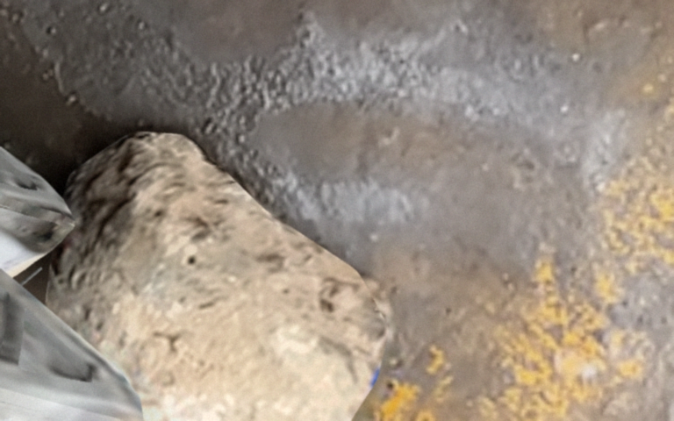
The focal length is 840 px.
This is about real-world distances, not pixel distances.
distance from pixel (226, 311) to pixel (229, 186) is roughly 2.7 in
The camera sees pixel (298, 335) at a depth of 14.5 in.
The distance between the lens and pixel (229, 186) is 16.0 in.
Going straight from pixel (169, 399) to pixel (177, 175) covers 4.2 in.
